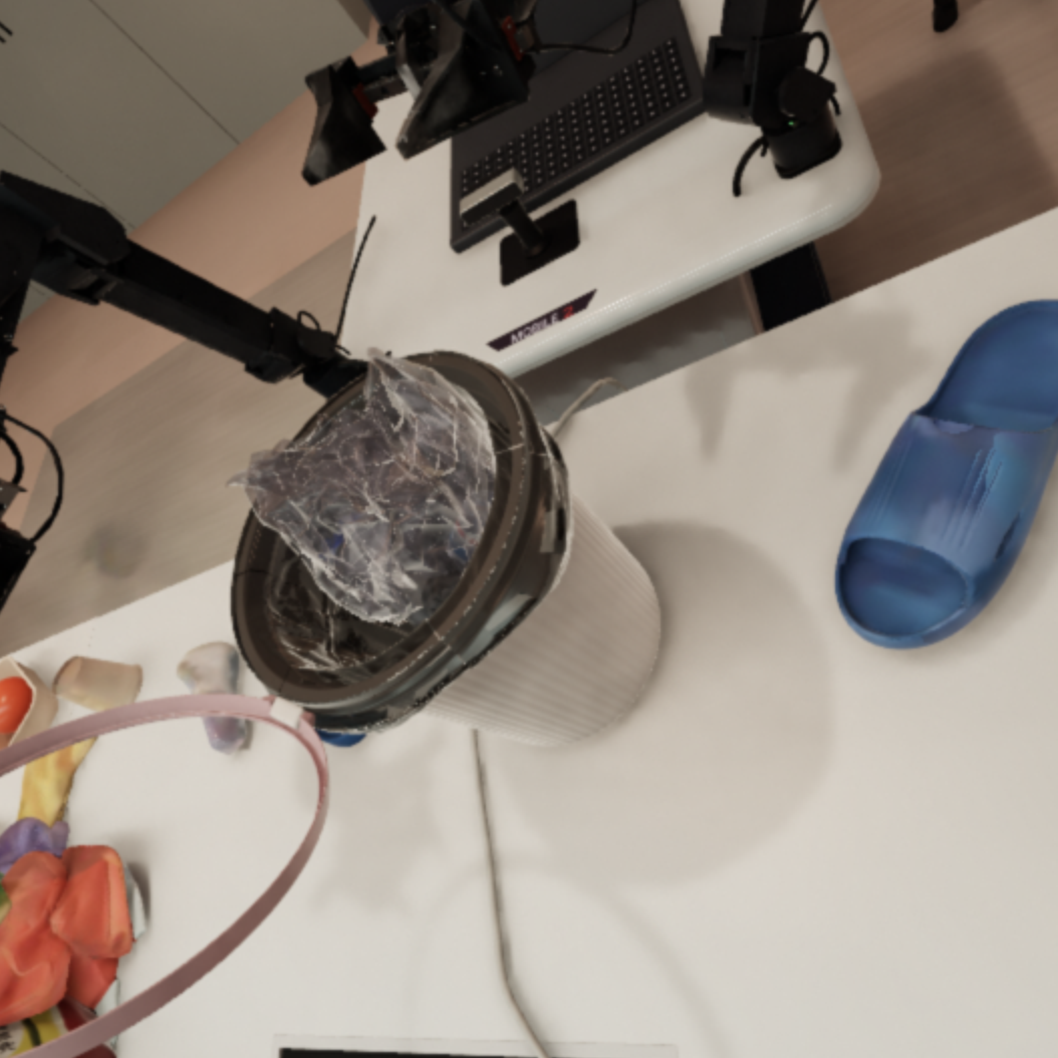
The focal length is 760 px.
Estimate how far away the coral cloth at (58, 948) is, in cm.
79.0
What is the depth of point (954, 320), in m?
0.593
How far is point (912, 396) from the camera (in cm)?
58.8
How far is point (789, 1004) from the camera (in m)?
0.473
